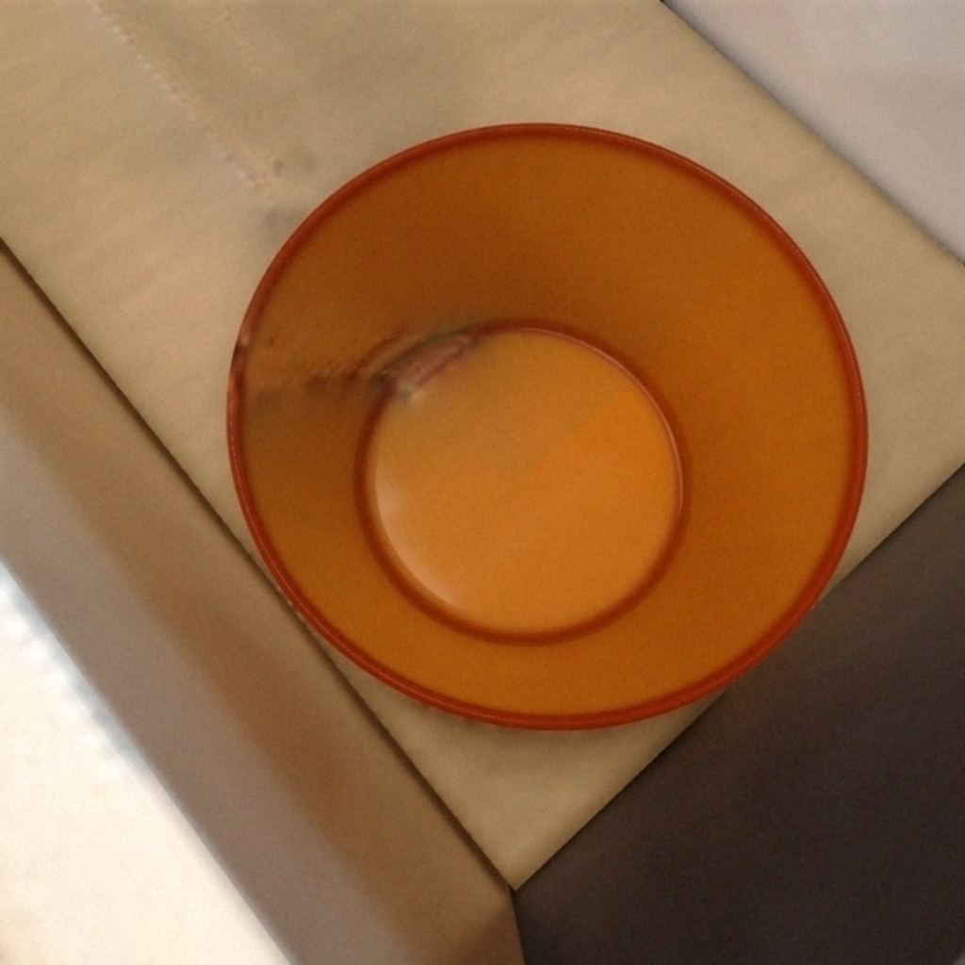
| the amber bowl at (x=480, y=503) width across | 8.2 cm |
| depth to the amber bowl at (x=480, y=503) | 12.6 cm |
